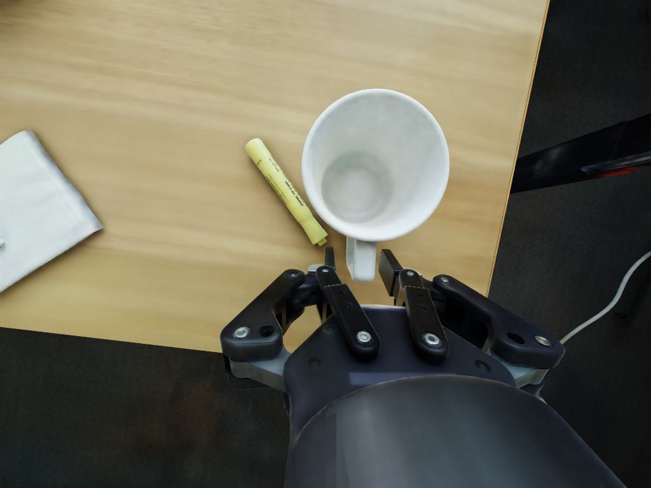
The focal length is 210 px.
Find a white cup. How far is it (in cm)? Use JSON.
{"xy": [357, 184], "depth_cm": 21.6}
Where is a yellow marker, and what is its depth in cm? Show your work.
Pixel: (299, 210)
Edges: (250, 141), (307, 219)
Size in pixels = √((307 - 250)² + (219 - 141)²) = 97 px
Physical size ≈ 9.1 cm
Depth = focal length · physical size / size in pixels = 210 · 9.1 / 97 = 19.7 cm
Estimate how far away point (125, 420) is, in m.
1.014
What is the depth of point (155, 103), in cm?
21.0
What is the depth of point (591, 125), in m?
0.947
